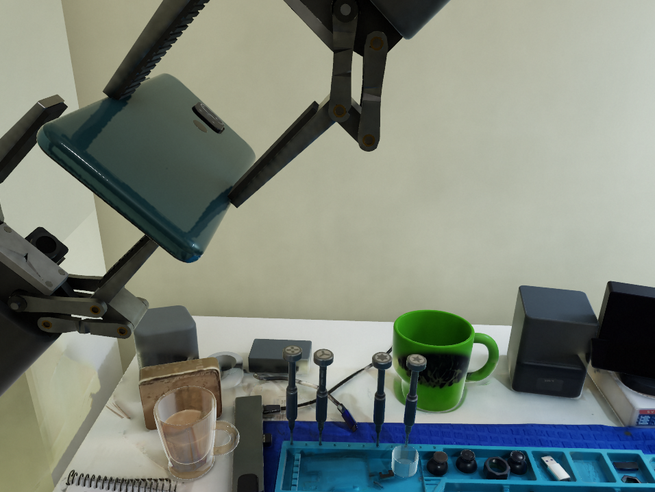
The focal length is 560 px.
### What's the straight distance from the phone back cover seen at (184, 211) over to the grey usb hub seen at (245, 476)? A rough figure will do.
40 centimeters

### How far does the camera sit from the grey usb hub seen at (245, 476)? A rough figure will do.
56 centimeters

### What's the depth of the clear small cup seen at (404, 463) in this frame? A rough figure will do.
58 centimeters

### whats closer to the camera the phone back cover seen at (184, 211) or the glass mug seen at (179, 433)
the phone back cover

### Can you see whether the dark grey speaker seen at (551, 351) or the spot at pixel (403, 230) is farther from the camera?
the spot at pixel (403, 230)

### Along the viewing direction, how far away is the spot at pixel (104, 481)? A rough figure will do.
56 centimeters

### how far away is the dark grey speaker seen at (551, 351) from the glass mug seen at (179, 433)
A rough figure will do.
43 centimeters

### Depth estimate for the spot at pixel (625, 384), please. A rough figure will do.
65 centimeters

